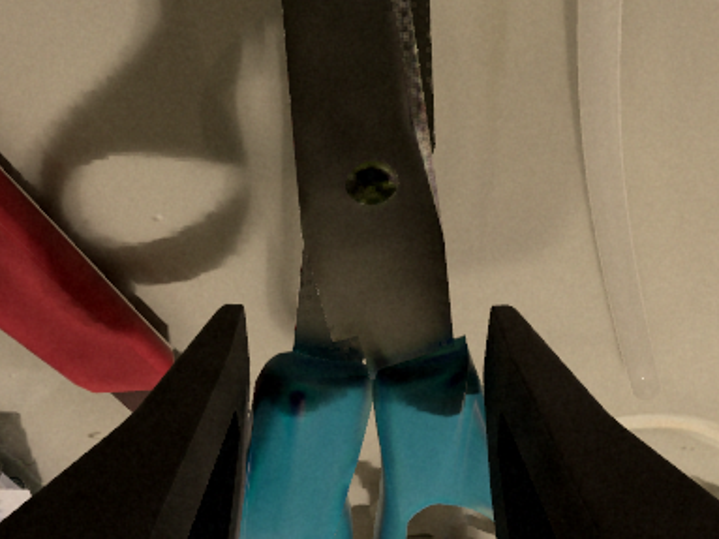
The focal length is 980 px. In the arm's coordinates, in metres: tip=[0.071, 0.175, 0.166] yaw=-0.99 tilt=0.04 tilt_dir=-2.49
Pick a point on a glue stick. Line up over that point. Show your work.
Glue stick: at (596, 130)
Going straight down, the gripper lands at: (362, 80)
Offset right in the image ≈ 0.044 m
Offset up in the image ≈ -0.005 m
Image right, in the arm's axes = (cos(yaw), sin(yaw)) = (cos(-0.99), sin(-0.99)) = (0.549, -0.836)
Image up, in the arm's axes = (-sin(yaw), cos(yaw)) = (0.836, 0.549)
Move = offset right · image right + offset up · image up = 0.044 · (0.549, -0.836) + (-0.005) · (0.836, 0.549) = (0.020, -0.040) m
Goal = tip + move = (0.071, 0.175) + (0.020, -0.040) = (0.091, 0.135) m
Length of the move = √(0.020² + (-0.040)²) = 0.045 m
Lined up before moving (within 0.02 m)? 0.045 ≥ 0.02, so no
